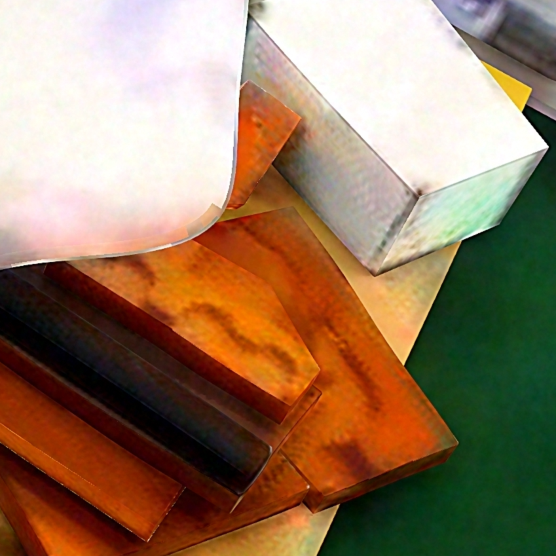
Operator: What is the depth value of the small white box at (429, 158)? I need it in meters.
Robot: roughly 0.812m
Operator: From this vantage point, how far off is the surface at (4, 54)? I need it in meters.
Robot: roughly 0.724m
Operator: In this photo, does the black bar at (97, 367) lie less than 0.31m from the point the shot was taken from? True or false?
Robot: false
